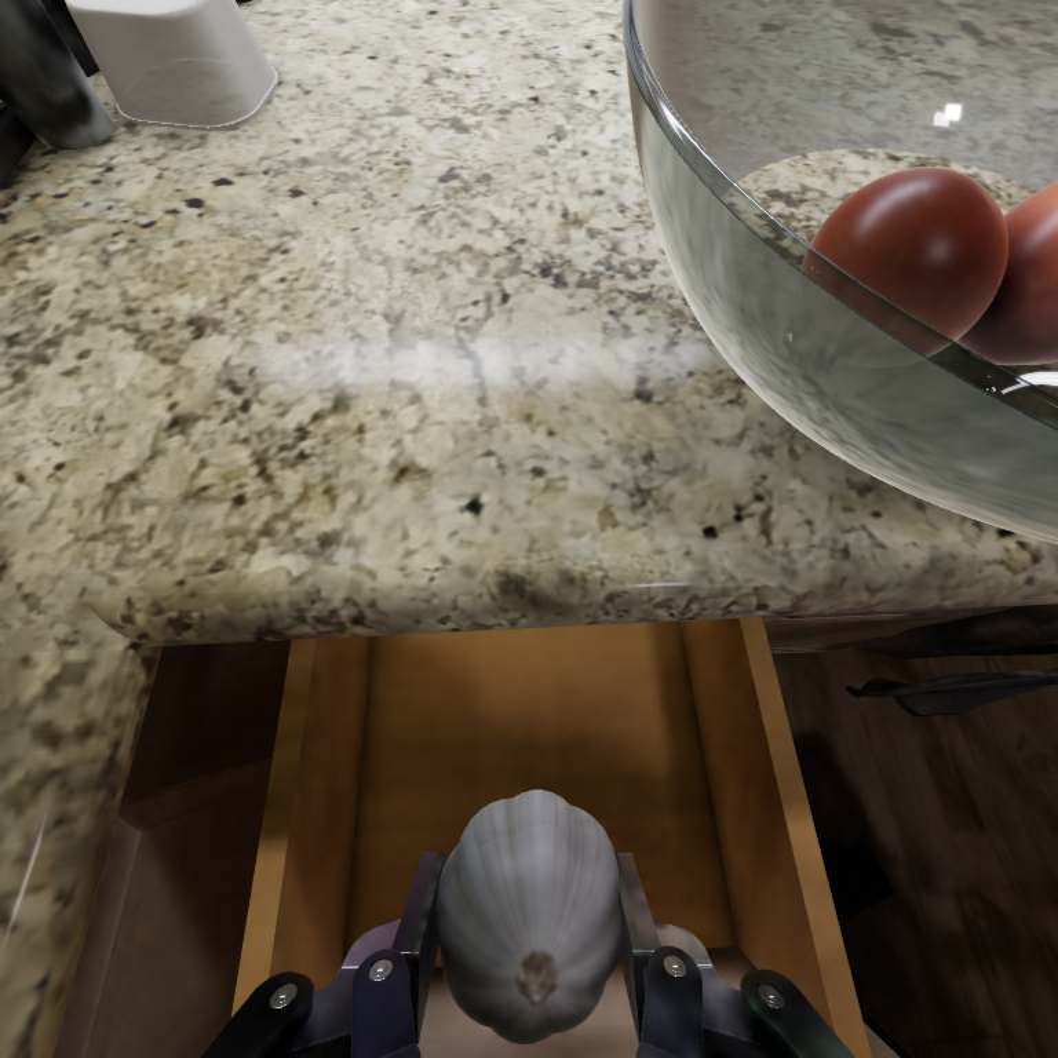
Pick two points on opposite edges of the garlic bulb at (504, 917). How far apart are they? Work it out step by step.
True size ≈ 5.3 cm
Edges: (435, 922), (619, 911)
Size in the image = √((619 - 435)² + (922 - 911)²) = 184 px
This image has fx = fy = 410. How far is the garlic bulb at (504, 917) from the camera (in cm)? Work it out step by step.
Distance = focal length · true size / size in the image = 410 · 5.3 / 184 = 11.8 cm
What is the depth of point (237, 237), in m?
0.220
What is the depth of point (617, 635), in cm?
30.9
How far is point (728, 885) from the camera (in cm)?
25.4
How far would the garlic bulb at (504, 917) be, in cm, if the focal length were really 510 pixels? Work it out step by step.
Distance = focal length · true size / size in the image = 510 · 5.3 / 184 = 14.7 cm
